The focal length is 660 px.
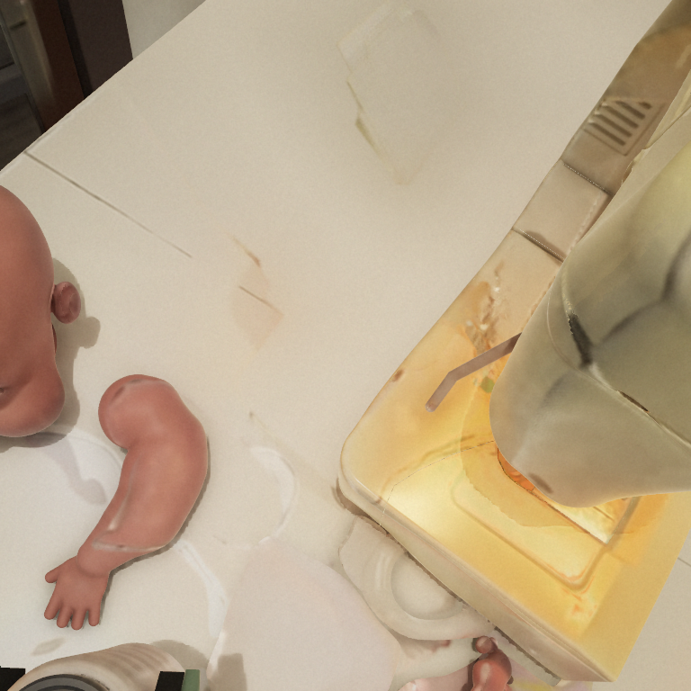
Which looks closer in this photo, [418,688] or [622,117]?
[418,688]

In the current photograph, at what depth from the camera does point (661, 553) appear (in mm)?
345

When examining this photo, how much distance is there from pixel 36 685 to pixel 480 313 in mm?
288

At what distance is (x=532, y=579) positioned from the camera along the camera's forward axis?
1.082 ft

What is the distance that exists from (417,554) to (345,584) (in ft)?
0.149

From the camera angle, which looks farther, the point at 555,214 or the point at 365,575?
the point at 555,214

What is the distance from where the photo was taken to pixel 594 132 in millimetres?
410

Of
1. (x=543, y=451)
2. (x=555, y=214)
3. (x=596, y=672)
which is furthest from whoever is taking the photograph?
(x=555, y=214)

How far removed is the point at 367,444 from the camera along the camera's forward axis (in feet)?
1.137

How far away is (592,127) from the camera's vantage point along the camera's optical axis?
408mm

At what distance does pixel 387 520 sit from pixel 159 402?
143 mm

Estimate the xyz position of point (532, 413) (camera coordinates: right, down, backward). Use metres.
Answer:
(0.068, 0.025, -0.241)

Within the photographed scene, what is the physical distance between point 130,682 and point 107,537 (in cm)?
17.7

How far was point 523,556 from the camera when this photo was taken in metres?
0.334

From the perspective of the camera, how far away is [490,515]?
34.0 centimetres

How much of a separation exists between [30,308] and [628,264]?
29.0cm

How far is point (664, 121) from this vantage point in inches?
9.87

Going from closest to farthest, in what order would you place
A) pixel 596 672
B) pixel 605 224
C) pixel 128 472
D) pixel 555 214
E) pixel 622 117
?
pixel 605 224 → pixel 596 672 → pixel 128 472 → pixel 622 117 → pixel 555 214

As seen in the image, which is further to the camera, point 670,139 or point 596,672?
point 596,672

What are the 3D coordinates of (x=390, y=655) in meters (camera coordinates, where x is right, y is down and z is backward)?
(0.025, 0.174, -0.372)

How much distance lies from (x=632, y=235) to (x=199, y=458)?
27.6 cm

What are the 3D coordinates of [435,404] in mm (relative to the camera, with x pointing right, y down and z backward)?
(45, 29, -332)

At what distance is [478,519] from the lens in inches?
13.33
